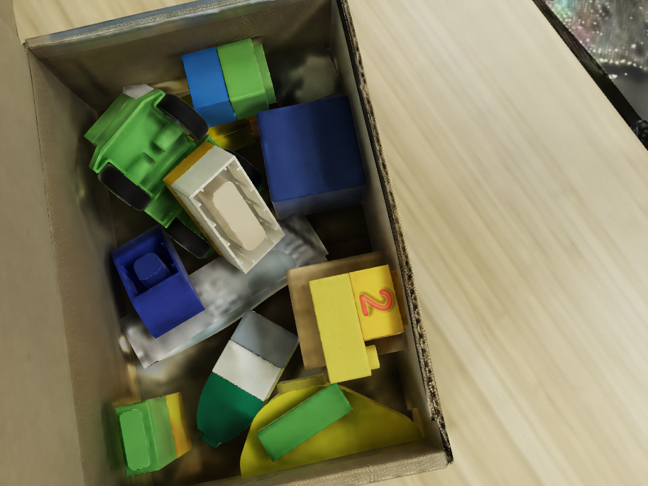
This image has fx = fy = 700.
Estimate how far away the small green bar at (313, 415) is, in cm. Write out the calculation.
Real size ≈ 4.8 cm
Edges: (264, 447), (344, 395)
Size in pixels = √((344 - 264)² + (447 - 395)²) = 95 px
Distance = focal length · real size / size in pixels = 700 · 4.8 / 95 = 35.4 cm
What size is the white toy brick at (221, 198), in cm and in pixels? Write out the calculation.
Real size ≈ 7.0 cm
Edges: (188, 154), (264, 255)
Size in pixels = √((264 - 188)² + (255 - 154)²) = 126 px
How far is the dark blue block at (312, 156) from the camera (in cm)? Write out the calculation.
Real size ≈ 5.1 cm
Edges: (265, 166), (359, 148)
Size in pixels = √((359 - 265)² + (166 - 148)²) = 96 px
Distance = focal length · real size / size in pixels = 700 · 5.1 / 96 = 37.2 cm
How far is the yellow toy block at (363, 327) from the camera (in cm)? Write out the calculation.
Real size ≈ 4.5 cm
Edges: (352, 272), (372, 369)
Size in pixels = √((372 - 352)² + (369 - 272)²) = 99 px
Distance = focal length · real size / size in pixels = 700 · 4.5 / 99 = 31.8 cm
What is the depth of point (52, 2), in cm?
46.7
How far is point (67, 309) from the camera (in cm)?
32.5
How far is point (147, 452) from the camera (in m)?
0.32
